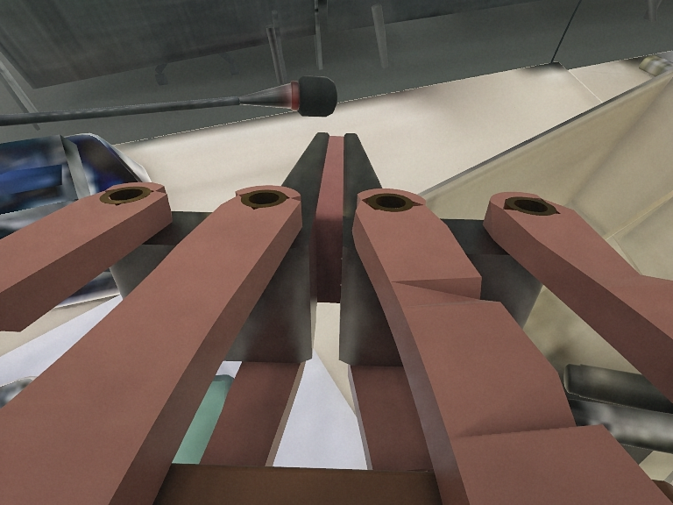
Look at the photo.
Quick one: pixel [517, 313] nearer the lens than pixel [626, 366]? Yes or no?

yes

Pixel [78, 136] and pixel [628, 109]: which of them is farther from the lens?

I think pixel [78, 136].

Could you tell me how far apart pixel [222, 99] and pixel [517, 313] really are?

Approximately 24.6 cm.

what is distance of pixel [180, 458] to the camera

17.5 cm.

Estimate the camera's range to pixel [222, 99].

I'd say 23.3 cm.

